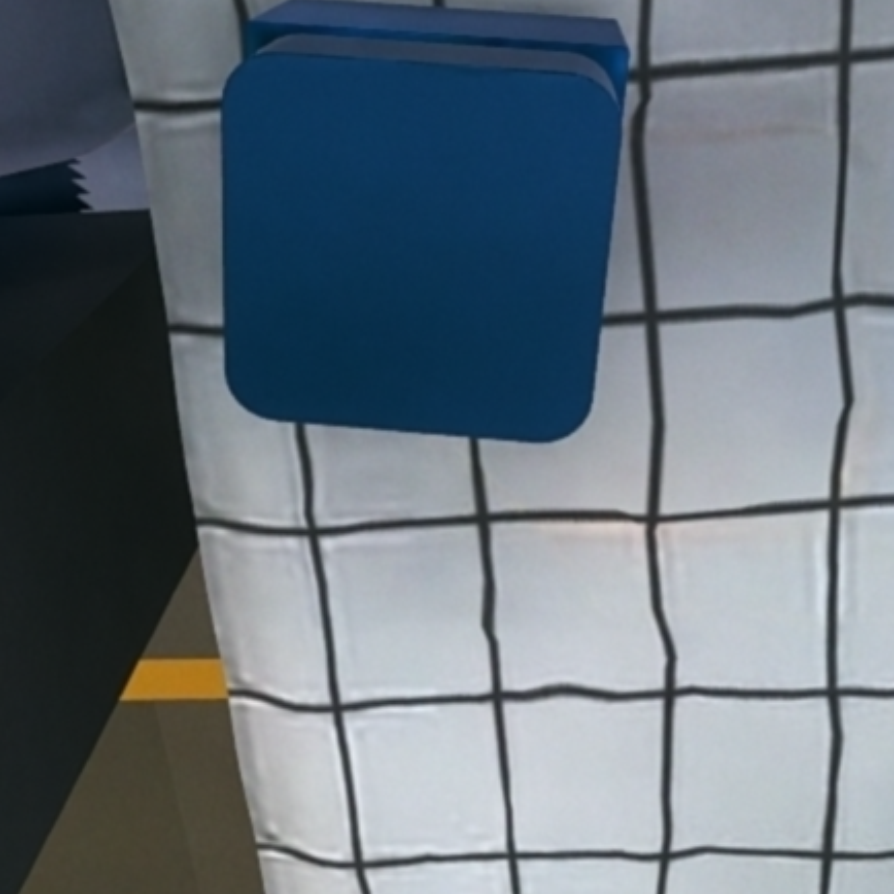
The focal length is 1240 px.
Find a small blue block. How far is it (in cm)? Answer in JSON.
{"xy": [476, 279], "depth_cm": 18.8}
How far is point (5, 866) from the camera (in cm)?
37.2
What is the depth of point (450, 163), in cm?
18.1
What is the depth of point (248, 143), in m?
0.183
